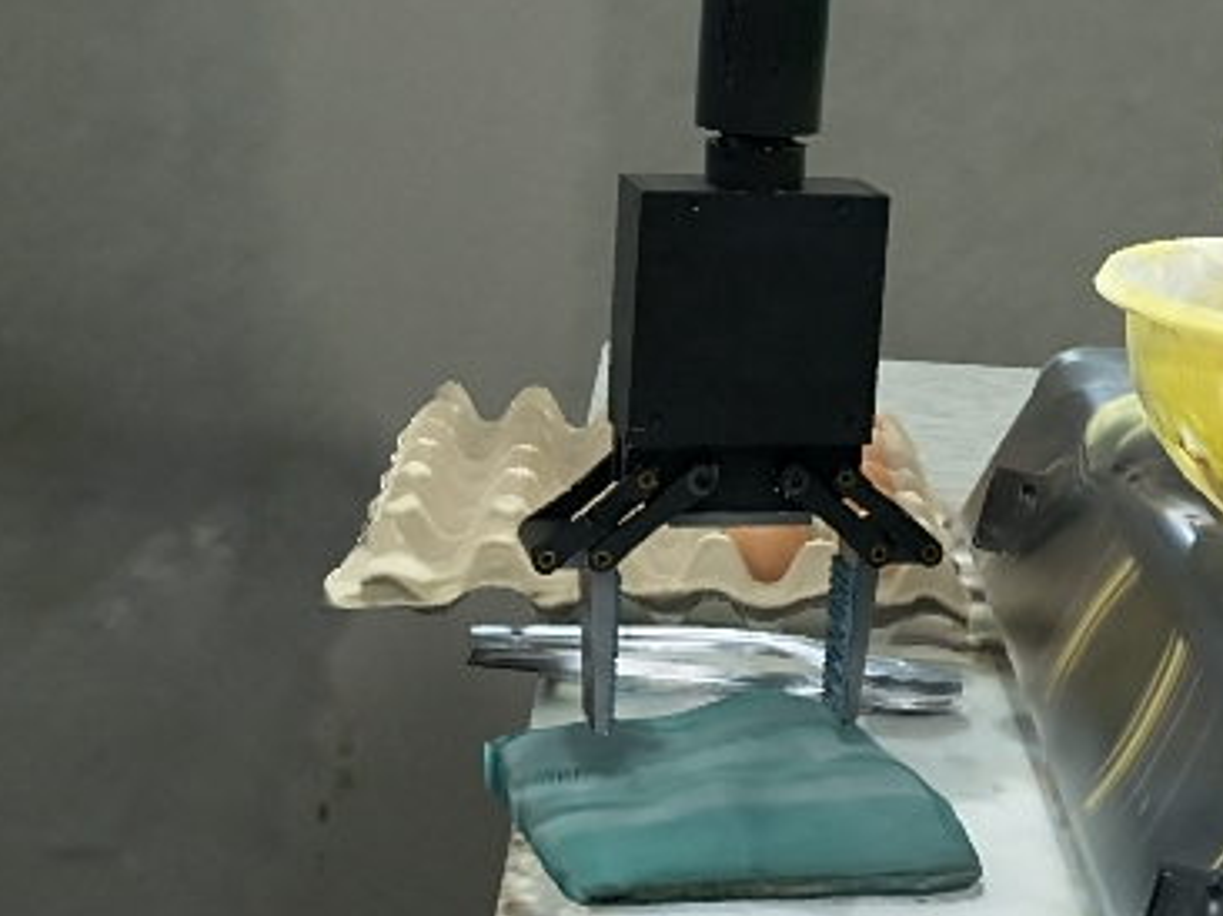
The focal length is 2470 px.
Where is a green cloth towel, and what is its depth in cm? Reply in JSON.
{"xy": [673, 807], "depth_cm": 89.4}
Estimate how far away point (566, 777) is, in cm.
91.7
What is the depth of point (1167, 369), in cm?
89.5
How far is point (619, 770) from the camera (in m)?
0.922
